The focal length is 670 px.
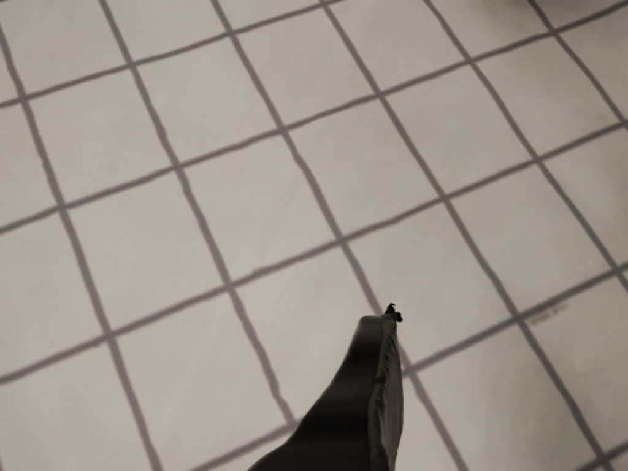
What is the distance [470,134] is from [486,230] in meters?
0.038

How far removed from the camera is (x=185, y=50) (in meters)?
0.250

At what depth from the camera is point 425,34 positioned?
260 mm

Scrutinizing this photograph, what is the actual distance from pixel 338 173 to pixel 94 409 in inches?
4.28

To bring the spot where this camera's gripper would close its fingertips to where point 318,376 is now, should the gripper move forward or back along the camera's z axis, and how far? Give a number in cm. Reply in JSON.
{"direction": "forward", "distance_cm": 8.7}

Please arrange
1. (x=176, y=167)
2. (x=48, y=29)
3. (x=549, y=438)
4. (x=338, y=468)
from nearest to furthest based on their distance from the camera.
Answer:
1. (x=338, y=468)
2. (x=549, y=438)
3. (x=176, y=167)
4. (x=48, y=29)

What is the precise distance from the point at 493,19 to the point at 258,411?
17.8cm

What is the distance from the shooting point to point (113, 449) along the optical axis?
0.619 ft

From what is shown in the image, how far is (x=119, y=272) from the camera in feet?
0.691

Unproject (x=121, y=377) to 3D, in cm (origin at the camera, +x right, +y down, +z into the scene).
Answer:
(-5.7, 4.2, 19.7)

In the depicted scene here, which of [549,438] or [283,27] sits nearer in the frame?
[549,438]

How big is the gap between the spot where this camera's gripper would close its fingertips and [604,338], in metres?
0.104

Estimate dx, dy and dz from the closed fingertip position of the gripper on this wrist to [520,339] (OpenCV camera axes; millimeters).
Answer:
(8, 12, 95)

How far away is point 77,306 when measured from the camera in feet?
0.674

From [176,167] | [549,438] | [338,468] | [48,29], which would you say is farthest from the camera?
[48,29]

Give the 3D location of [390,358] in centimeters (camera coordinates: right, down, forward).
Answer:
(1.1, 1.8, 9.8)

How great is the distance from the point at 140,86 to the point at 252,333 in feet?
0.332

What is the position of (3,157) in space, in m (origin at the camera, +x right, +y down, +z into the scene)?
(-0.105, -0.026, 0.225)

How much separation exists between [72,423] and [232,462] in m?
0.047

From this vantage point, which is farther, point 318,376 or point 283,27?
point 283,27

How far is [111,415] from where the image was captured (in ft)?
0.631

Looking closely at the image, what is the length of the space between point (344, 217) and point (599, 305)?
8.7 cm

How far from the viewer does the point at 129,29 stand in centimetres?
25.2

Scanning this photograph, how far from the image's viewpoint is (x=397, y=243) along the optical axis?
22.1cm

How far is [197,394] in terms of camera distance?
19.6cm

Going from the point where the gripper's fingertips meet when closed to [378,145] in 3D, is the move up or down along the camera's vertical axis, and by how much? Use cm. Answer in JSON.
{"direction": "up", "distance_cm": 5.2}
